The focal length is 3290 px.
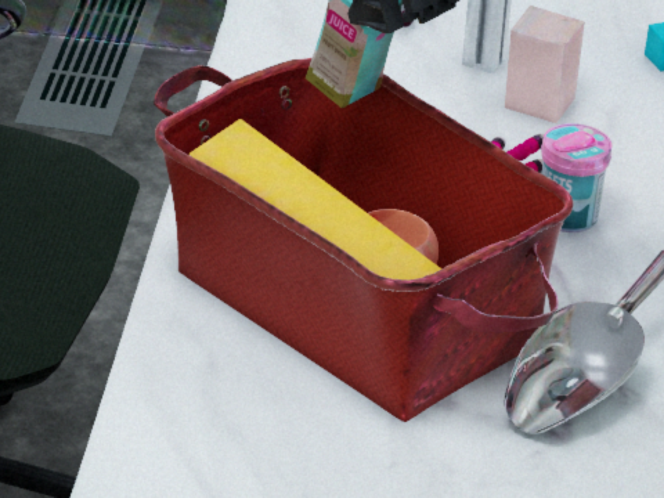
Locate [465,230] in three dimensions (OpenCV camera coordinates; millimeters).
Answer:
(133, -19, 3272)

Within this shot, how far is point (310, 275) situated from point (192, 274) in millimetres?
198

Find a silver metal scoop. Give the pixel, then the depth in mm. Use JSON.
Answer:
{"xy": [595, 345], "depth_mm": 3221}

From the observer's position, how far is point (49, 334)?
12.120 feet

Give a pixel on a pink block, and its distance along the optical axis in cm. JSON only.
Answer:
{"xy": [531, 89], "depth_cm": 356.4}

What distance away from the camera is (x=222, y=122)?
3.279 m

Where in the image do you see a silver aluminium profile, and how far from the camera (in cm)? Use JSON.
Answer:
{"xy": [490, 15], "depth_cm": 360.9}

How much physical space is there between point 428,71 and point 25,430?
0.881 meters

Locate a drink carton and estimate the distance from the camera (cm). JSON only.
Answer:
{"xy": [342, 78], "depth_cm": 322.8}

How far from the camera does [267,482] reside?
3.042 m

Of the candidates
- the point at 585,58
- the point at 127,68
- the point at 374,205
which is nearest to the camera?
the point at 374,205

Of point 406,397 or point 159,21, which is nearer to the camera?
point 406,397

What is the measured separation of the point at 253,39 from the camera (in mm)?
3673

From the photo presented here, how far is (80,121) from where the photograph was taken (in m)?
4.822

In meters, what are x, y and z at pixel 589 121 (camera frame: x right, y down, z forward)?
(0.281, -0.139, 3.583)

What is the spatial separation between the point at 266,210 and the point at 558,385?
13.22 inches

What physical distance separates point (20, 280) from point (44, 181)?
0.202 metres

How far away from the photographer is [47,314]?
3.720m

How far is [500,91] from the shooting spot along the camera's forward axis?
361.9 cm

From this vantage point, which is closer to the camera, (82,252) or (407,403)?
(407,403)

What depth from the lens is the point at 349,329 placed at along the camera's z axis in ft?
10.252
